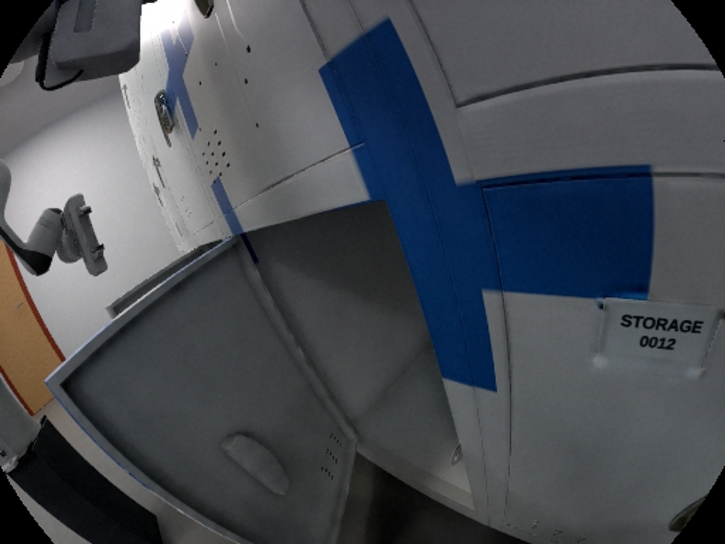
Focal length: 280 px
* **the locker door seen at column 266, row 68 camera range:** 14 cm
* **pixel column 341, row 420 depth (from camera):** 48 cm
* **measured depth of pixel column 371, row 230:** 57 cm
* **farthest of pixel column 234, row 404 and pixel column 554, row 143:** pixel column 234, row 404
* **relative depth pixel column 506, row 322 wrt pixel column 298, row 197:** -7 cm
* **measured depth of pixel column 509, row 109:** 7 cm
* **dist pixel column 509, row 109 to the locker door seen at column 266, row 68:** 15 cm
